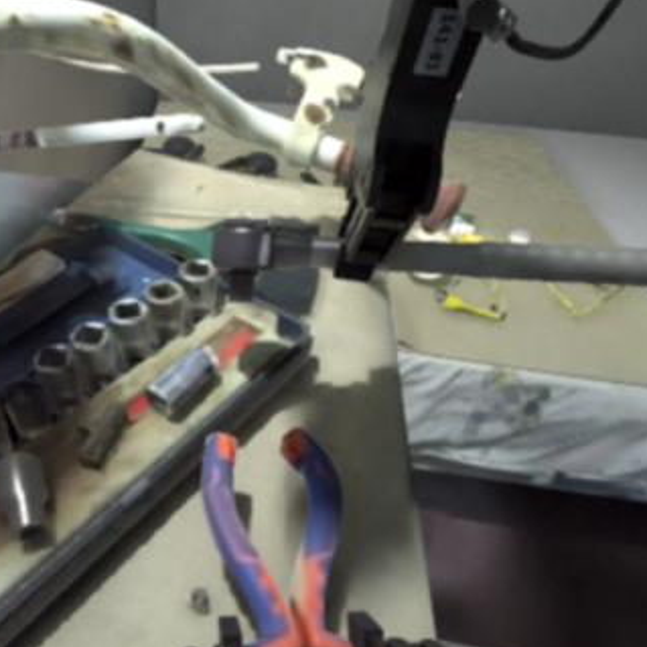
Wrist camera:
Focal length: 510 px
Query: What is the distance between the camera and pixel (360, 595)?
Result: Approx. 23.7 cm
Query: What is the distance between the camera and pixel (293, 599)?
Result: Approx. 18.7 cm
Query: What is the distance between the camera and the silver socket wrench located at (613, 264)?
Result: Approx. 27.1 cm
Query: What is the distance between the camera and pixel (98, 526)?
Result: Approx. 20.0 cm
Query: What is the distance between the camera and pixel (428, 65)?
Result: Approx. 18.6 cm
